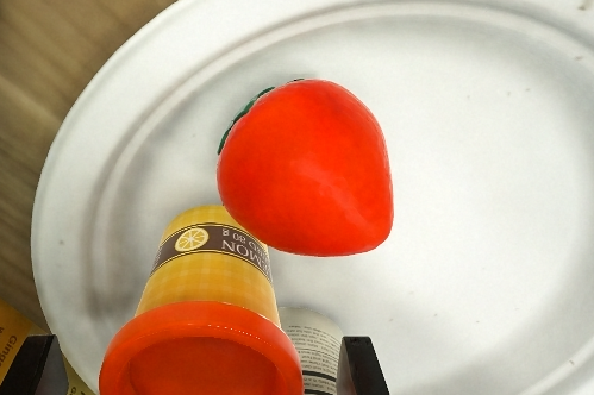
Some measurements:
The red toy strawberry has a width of 4 cm.
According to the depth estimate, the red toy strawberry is 10 cm from the camera.
